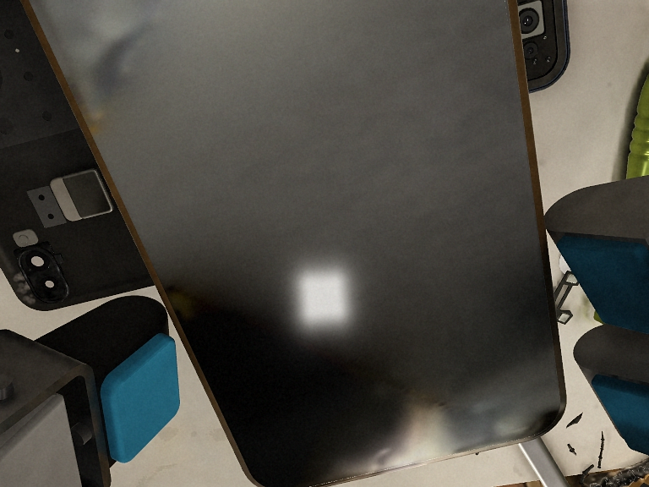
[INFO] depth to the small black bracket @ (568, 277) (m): 0.22
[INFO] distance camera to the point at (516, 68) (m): 0.10
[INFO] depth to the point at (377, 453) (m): 0.14
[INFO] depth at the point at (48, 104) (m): 0.18
